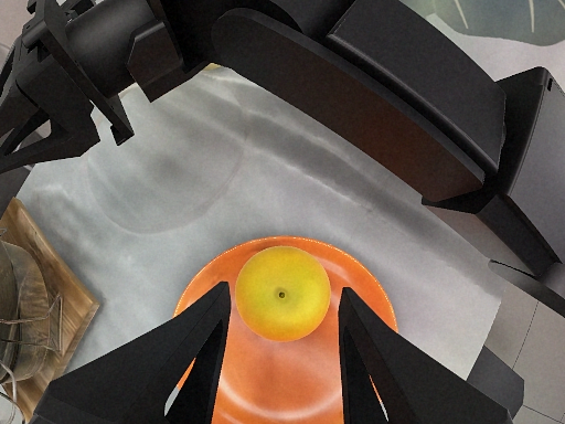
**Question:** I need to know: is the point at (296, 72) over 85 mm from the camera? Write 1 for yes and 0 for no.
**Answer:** 1

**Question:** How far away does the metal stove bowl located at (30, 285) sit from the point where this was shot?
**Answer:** 201 mm

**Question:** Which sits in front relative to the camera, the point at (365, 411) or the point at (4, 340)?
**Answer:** the point at (365, 411)

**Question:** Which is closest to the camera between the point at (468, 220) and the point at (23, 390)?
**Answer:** the point at (468, 220)

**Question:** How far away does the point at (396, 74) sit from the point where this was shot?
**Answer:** 102 mm

